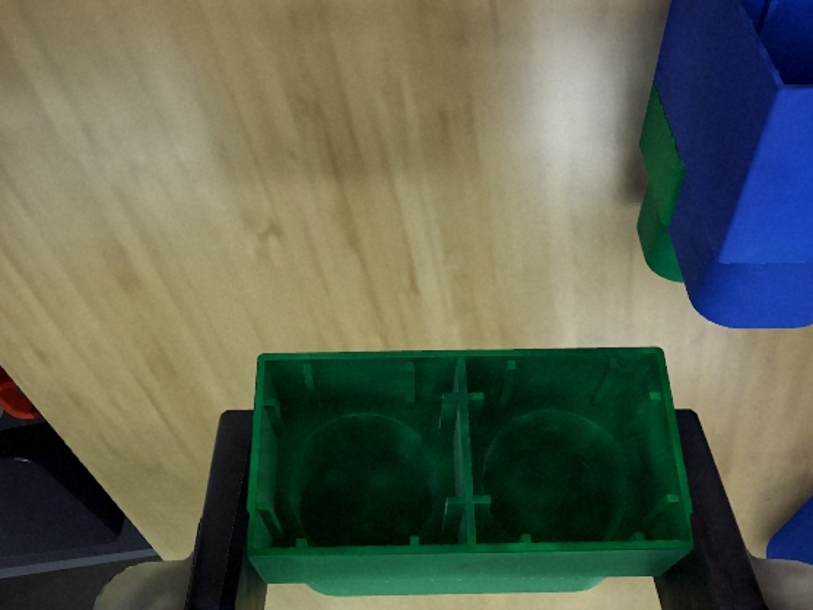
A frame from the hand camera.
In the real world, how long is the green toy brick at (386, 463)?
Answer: It measures roughly 2.5 inches.
